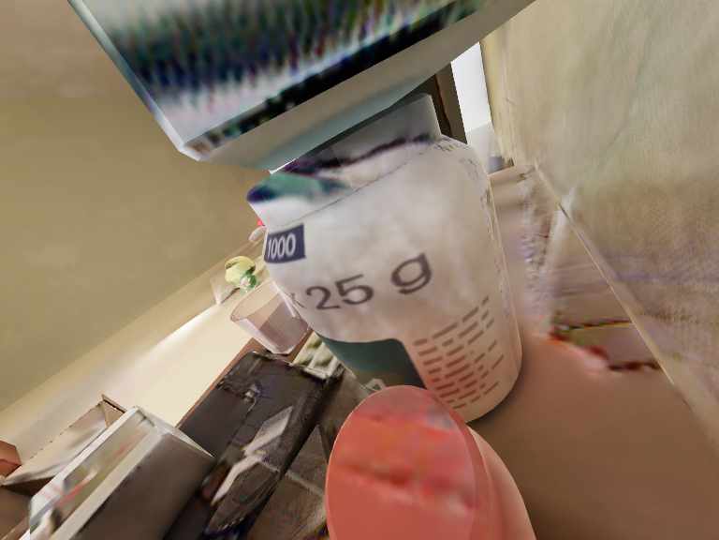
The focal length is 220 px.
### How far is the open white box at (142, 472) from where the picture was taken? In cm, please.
Somewhere near 13.7 cm.

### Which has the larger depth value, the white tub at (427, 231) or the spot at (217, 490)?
The spot at (217, 490) is farther.

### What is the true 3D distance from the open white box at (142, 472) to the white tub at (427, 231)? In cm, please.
22.3 cm or so.

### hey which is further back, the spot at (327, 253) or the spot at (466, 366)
The spot at (466, 366), it's more distant.

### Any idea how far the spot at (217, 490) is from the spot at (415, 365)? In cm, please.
Just about 17.2 cm.

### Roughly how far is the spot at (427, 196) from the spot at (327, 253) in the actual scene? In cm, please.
My estimate is 3.8 cm.

